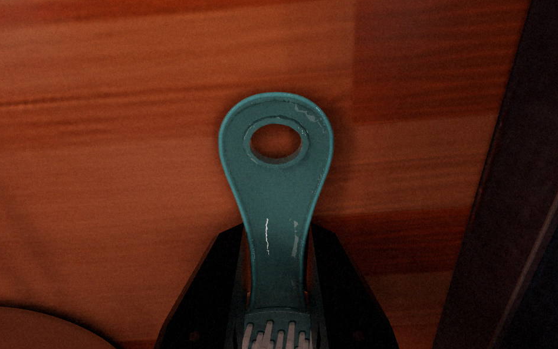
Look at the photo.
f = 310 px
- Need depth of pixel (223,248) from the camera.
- around 83 mm
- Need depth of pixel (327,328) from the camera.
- around 62 mm
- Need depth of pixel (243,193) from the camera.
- around 87 mm
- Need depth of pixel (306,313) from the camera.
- around 98 mm
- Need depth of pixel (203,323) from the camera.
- around 63 mm
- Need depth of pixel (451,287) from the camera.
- around 123 mm
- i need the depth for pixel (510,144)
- around 84 mm
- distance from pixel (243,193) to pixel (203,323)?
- around 35 mm
